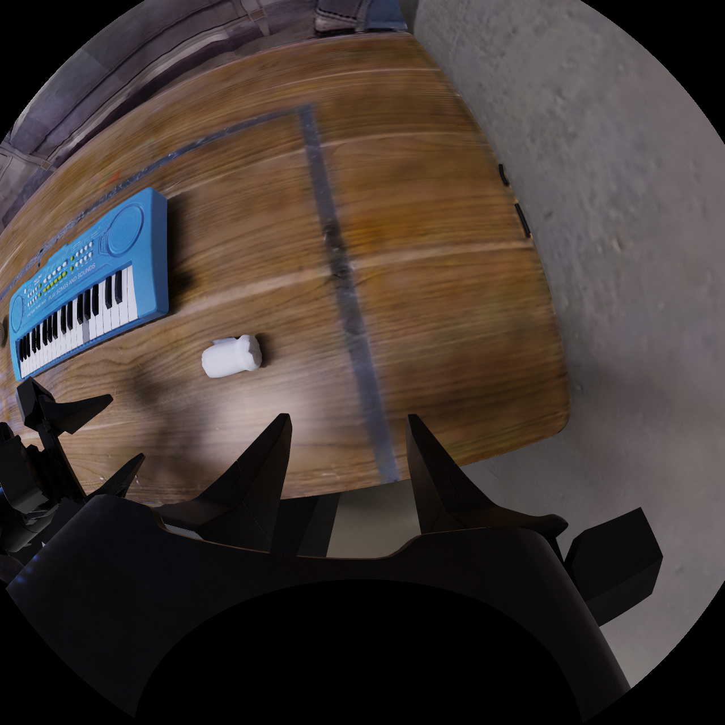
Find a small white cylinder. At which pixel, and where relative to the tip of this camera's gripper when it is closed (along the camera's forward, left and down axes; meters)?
(233, 354), offset (0.120, 0.111, -0.034)

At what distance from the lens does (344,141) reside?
285mm

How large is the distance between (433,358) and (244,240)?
236mm

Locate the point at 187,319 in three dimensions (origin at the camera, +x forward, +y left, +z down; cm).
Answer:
(28.1, 19.4, -4.8)

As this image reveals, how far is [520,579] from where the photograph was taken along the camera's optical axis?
1.2 cm

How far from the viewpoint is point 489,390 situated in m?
0.273

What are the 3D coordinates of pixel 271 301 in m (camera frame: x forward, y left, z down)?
(0.279, 0.092, -0.062)

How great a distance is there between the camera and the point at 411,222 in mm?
280

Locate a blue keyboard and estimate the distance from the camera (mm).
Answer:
[122, 255], 241 mm

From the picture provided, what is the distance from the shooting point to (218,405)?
0.277 metres

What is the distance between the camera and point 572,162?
174 millimetres

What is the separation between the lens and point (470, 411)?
27.2cm

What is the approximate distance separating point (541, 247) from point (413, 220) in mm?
152

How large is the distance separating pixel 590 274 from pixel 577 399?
0.450ft

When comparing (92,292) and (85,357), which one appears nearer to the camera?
(92,292)

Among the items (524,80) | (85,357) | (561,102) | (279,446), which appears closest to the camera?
(279,446)

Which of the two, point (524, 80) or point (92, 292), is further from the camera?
point (92, 292)

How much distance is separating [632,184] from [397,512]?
4.151 ft

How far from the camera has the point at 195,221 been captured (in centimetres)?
28.5
